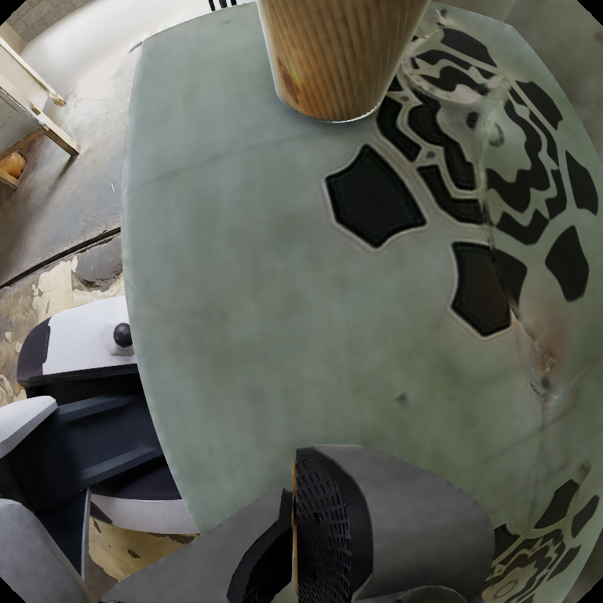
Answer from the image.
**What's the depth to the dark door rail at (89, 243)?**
84.7 centimetres

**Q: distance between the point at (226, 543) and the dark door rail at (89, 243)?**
116.6 centimetres

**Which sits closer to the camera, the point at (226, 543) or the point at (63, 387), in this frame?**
the point at (226, 543)

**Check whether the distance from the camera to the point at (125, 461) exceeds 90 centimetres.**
no

